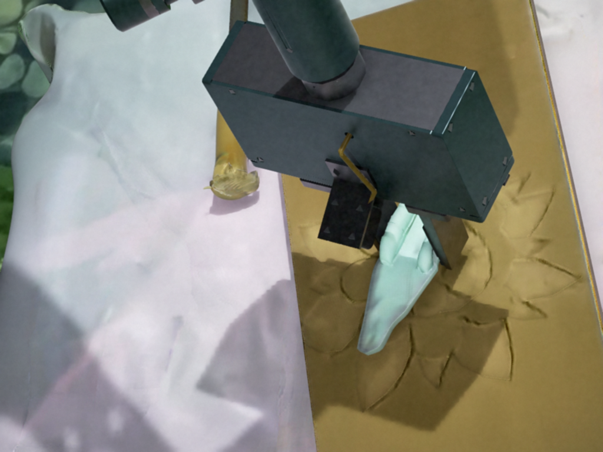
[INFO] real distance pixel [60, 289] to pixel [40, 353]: 5 cm
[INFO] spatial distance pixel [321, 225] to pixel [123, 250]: 23 cm
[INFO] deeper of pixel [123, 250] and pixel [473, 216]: pixel [123, 250]
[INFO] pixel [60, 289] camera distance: 143 cm
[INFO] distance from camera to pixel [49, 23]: 158 cm
